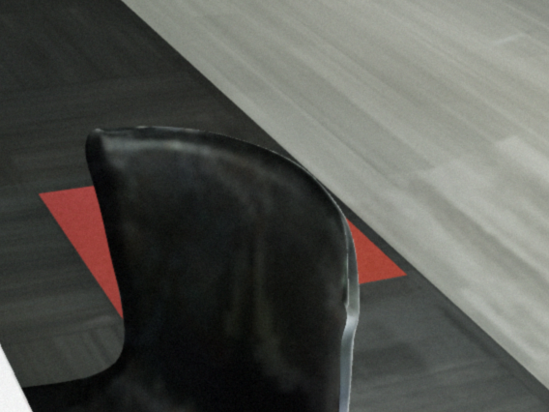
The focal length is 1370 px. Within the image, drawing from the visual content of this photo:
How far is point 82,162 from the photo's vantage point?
10.731 ft

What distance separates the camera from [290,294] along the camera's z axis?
1369 mm

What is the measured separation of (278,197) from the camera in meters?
1.39

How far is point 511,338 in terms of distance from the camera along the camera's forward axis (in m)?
2.65

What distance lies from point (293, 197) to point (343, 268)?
0.470 feet

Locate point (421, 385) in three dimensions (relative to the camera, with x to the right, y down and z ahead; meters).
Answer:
(0.268, 0.326, 2.491)

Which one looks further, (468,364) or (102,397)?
(468,364)

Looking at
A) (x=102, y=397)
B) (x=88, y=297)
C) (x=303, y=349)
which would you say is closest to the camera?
(x=303, y=349)

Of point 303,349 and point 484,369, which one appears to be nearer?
point 303,349

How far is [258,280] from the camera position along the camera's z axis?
1.42 m

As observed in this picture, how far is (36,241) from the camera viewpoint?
2.91 meters

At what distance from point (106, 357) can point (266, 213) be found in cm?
118.6

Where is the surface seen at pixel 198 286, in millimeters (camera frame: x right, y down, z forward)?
(-83, 88, 1498)

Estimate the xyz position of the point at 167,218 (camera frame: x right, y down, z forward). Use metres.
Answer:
(-0.118, 0.013, 1.511)

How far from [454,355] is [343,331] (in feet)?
4.73

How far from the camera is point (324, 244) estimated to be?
130.9 cm

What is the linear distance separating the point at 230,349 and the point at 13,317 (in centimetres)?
124.6

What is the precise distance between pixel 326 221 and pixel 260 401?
229 millimetres

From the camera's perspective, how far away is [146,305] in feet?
5.17

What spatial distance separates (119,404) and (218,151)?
0.34 metres

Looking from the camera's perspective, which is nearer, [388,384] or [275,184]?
[275,184]

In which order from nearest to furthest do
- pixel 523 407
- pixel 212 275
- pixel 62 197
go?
pixel 212 275 < pixel 523 407 < pixel 62 197

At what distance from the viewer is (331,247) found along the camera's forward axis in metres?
1.30
